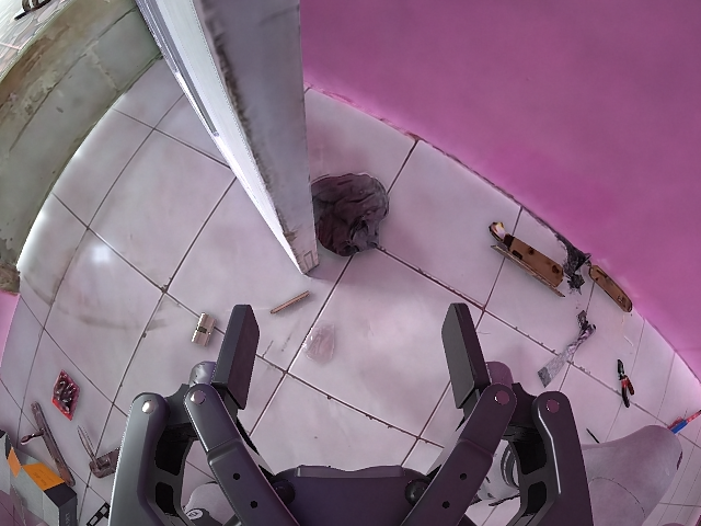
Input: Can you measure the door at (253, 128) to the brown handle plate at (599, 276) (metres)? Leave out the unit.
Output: 0.861
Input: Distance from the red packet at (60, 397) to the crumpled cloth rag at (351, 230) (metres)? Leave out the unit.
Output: 0.826
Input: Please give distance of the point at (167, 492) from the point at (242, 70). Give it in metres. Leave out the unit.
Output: 0.158
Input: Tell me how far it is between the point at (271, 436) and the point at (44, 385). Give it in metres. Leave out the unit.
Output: 0.648
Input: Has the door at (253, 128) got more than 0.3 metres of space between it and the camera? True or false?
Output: false
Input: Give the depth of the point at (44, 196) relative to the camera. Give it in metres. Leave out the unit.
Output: 0.557
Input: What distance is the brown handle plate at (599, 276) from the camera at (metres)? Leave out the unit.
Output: 0.627
